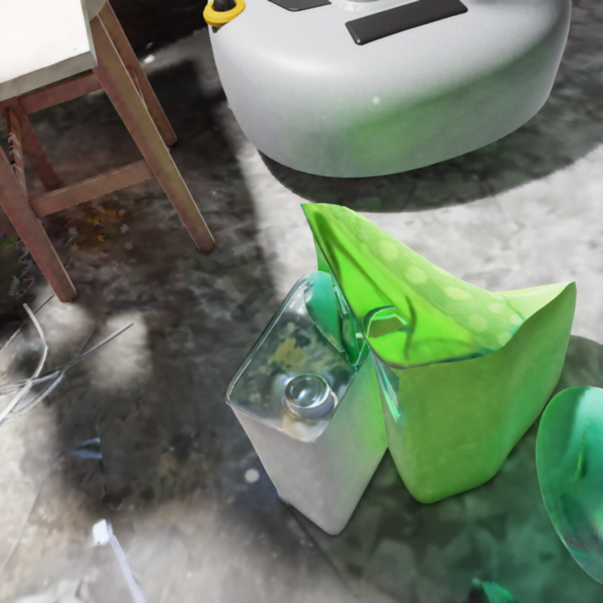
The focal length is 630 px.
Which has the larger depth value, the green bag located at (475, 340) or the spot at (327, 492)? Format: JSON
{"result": "spot at (327, 492)"}
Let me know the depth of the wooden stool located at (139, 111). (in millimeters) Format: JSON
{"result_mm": 883}
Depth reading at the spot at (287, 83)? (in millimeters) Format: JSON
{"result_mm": 929}
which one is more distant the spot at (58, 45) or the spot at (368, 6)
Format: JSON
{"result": "spot at (368, 6)"}
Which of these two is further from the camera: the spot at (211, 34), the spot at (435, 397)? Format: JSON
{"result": "spot at (211, 34)"}
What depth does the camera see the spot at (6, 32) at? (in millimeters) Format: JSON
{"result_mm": 626}
